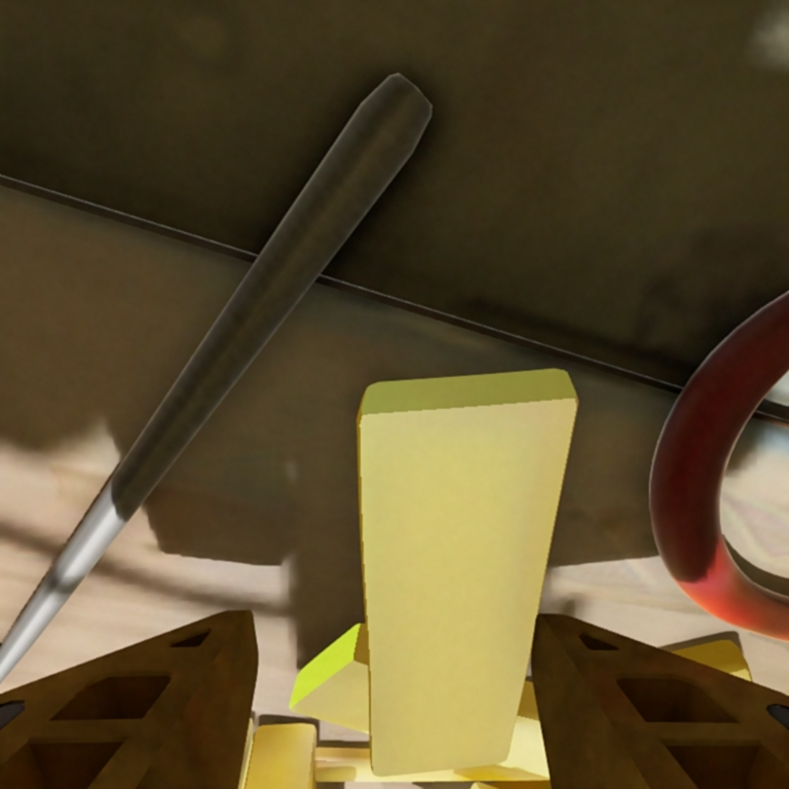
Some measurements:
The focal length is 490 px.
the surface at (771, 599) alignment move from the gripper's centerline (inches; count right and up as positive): [3, 0]
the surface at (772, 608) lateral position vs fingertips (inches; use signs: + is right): 3
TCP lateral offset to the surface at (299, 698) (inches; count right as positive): -1
